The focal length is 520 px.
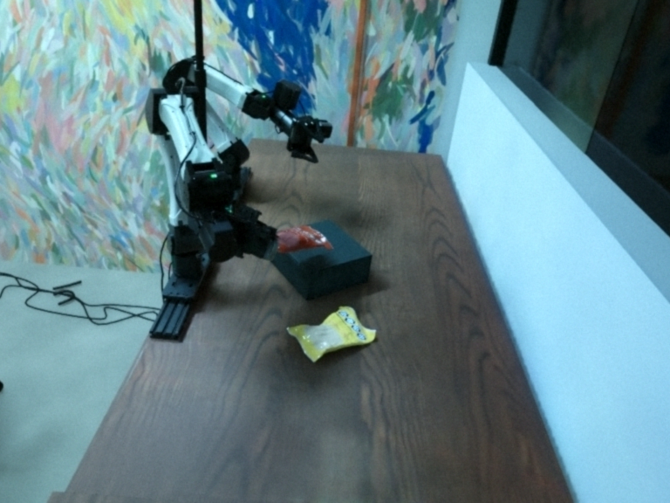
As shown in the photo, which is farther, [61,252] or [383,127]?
[61,252]

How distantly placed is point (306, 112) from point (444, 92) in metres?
0.552

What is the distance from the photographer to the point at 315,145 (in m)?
2.151

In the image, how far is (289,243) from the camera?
1137mm

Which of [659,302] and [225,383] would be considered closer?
[659,302]

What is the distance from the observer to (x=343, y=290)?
4.269 feet

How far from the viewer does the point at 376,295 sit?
1.293 metres

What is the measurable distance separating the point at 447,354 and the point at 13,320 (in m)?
1.920

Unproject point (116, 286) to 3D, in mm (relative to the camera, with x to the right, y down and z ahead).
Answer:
(-1019, 165, 2451)

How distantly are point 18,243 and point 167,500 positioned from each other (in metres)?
2.157

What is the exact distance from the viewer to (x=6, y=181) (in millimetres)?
2334

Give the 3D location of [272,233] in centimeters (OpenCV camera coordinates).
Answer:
(-12.1, -3.5, 102.1)

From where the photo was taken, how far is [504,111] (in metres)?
1.479

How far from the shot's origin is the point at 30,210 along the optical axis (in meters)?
2.405

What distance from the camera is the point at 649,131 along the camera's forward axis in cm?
94.3

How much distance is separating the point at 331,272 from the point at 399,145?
108.0 cm

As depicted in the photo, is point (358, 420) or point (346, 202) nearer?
point (358, 420)
